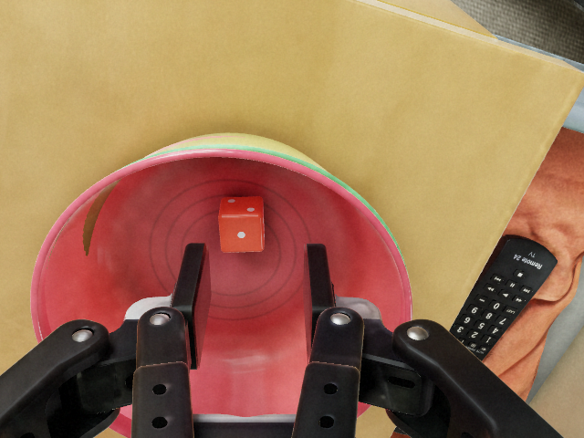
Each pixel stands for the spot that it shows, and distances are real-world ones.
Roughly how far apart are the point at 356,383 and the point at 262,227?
8.8 cm

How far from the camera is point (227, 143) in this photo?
175mm

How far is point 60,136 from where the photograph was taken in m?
0.21

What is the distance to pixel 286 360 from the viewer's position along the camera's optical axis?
0.801 ft

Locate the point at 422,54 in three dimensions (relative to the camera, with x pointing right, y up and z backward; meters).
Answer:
(0.043, 0.055, -0.200)

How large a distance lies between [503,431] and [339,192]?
75 mm

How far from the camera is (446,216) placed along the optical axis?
0.23 m

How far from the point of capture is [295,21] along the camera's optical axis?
194 millimetres

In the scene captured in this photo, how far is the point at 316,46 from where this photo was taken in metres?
0.20

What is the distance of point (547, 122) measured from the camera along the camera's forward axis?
0.21 m

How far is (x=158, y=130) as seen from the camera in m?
0.21

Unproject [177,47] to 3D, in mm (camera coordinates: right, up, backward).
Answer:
(-38, 56, -196)

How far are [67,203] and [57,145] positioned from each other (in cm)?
2.3

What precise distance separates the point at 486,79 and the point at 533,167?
0.04 m

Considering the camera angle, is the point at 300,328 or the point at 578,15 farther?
the point at 578,15

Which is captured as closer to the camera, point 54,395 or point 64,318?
point 54,395

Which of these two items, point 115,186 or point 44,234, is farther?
point 44,234
